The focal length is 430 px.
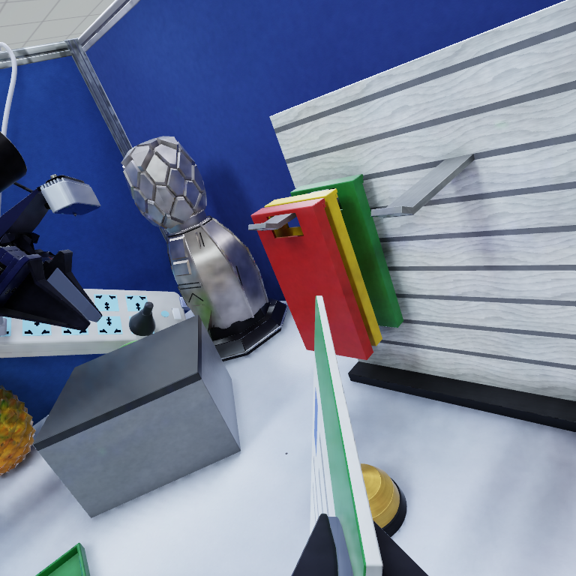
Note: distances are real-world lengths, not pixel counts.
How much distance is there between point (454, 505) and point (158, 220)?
0.44m

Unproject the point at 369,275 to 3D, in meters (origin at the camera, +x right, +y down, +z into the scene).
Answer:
(0.065, -0.010, 0.341)

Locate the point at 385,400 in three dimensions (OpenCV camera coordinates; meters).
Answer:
(0.089, 0.104, 0.393)

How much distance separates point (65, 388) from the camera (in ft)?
1.42

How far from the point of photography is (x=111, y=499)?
0.39m

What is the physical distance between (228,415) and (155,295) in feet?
1.00

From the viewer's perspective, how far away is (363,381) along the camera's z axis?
0.42m

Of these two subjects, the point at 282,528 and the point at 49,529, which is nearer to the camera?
the point at 282,528

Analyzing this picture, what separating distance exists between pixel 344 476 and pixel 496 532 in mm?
250

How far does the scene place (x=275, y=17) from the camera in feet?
1.44

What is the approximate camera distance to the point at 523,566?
237 millimetres

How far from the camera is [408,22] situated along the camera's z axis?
367 mm

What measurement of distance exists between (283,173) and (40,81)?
385 millimetres

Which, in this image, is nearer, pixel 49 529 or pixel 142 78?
pixel 49 529

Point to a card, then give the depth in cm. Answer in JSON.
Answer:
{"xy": [331, 482], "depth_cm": 9.0}

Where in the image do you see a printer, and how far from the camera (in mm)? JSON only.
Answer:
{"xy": [112, 429], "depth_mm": 367}

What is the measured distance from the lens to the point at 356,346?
326 millimetres

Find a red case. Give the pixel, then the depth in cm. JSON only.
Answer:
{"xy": [317, 258], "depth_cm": 30.2}

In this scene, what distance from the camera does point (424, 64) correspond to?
9.98 inches

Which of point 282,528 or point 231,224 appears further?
point 231,224
